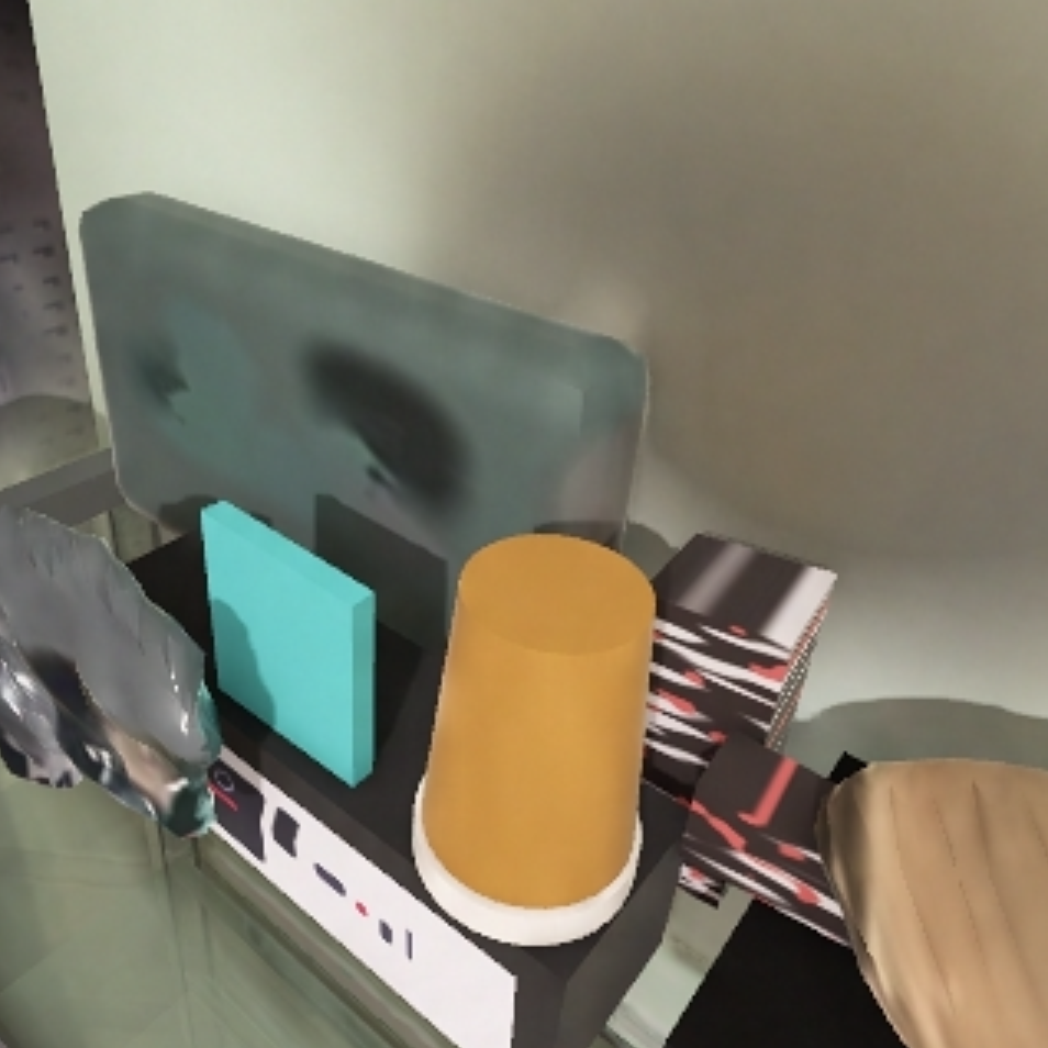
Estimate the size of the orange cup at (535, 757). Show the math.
Actual span ≈ 16.3 cm
Endpoints: (515, 941), (560, 537)
Span in pixels = √((560 − 515)² + (941 − 537)²) = 406 px
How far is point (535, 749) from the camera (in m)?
0.338
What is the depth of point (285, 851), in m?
0.489
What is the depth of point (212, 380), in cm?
64.9
